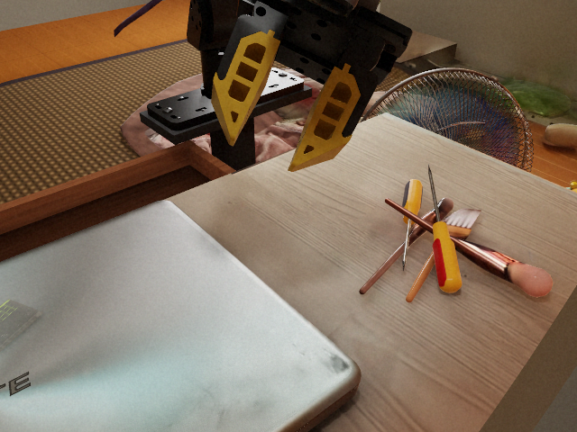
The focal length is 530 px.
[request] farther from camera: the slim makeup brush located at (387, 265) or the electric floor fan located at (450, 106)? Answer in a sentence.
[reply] For the slim makeup brush located at (387, 265) versus the electric floor fan located at (450, 106), the deeper object is the electric floor fan.
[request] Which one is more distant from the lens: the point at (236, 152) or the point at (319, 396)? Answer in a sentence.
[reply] Measured from the camera, the farther of the point at (236, 152) and the point at (319, 396) is the point at (236, 152).
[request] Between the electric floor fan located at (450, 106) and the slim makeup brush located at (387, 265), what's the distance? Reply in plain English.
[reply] Straight-line distance, the electric floor fan located at (450, 106) to the slim makeup brush located at (387, 265): 722mm.
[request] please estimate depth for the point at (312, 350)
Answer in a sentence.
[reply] From the viewpoint of this photo, the point at (312, 350) is 323mm away.
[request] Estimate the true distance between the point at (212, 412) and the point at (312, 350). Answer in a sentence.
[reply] The vector from the point at (212, 412) to the point at (312, 350) has a length of 70mm.
